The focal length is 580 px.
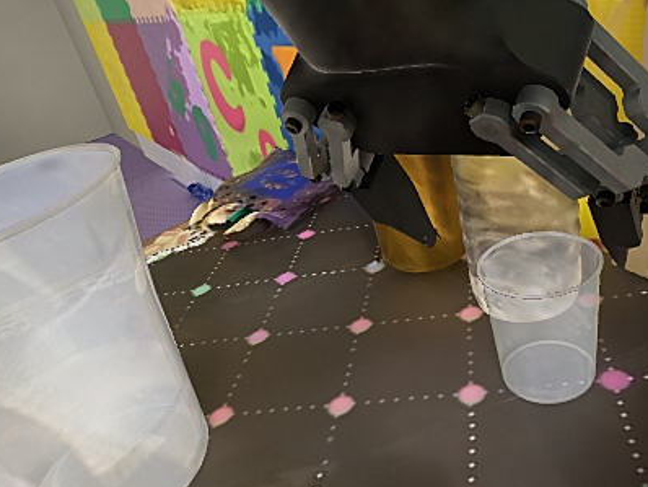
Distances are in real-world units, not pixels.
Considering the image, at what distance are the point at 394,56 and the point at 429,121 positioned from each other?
0.04 meters

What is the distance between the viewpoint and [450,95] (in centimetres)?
15.2

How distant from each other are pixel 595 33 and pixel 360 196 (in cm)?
10.9

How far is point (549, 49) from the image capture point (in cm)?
13.4

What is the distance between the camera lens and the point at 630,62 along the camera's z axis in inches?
5.97

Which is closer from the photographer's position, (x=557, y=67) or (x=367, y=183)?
(x=557, y=67)

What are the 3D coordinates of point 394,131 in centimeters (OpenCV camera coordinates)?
(2.2, -3.4, 17.8)

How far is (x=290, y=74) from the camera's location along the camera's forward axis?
0.582 feet

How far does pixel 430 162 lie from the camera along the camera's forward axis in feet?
1.20

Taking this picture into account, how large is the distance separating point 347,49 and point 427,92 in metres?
0.03

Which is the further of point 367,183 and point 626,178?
point 367,183

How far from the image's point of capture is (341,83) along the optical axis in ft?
0.55

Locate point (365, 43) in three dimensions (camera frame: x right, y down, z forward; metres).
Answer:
(0.010, -0.044, 0.132)

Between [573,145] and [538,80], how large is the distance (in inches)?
0.74

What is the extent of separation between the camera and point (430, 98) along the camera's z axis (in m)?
0.16

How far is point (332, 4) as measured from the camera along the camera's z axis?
4.92 inches
